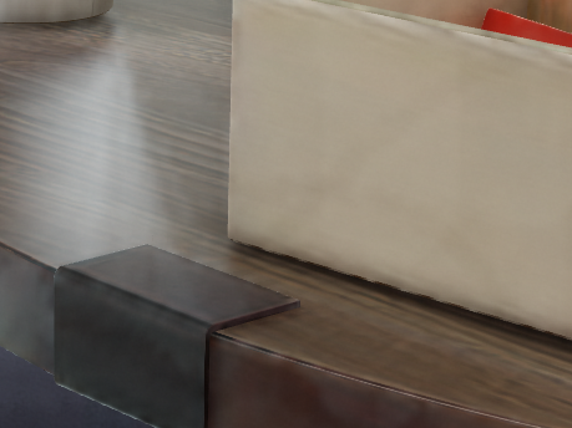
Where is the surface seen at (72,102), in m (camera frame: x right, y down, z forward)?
(-0.059, -0.031, 0.711)

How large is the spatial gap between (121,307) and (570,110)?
0.349ft

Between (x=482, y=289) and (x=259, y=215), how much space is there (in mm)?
63

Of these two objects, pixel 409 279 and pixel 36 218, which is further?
pixel 36 218

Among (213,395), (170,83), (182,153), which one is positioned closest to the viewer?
(213,395)

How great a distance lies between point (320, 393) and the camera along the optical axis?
0.518 meters

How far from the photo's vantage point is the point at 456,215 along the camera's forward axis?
54.8cm

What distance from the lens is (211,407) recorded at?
1.770ft

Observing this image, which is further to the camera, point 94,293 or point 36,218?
point 36,218

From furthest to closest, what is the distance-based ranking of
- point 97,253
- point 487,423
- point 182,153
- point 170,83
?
point 170,83, point 182,153, point 97,253, point 487,423

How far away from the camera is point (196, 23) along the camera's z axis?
80.9cm

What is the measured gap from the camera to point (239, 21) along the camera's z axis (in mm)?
576

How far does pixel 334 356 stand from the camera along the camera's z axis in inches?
20.63

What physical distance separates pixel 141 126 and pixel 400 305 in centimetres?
15.4

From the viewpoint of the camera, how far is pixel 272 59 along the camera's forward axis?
57.2cm

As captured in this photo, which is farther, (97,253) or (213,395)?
(97,253)

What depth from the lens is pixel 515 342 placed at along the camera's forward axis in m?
0.536

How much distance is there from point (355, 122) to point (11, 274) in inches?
3.48

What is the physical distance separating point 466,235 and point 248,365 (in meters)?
0.056

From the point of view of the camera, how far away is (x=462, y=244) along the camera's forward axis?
0.549 metres

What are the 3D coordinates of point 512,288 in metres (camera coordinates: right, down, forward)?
(0.048, 0.016, 0.542)

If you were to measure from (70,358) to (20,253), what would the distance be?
29 mm

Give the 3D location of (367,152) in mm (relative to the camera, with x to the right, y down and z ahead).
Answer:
(18, -13, 560)
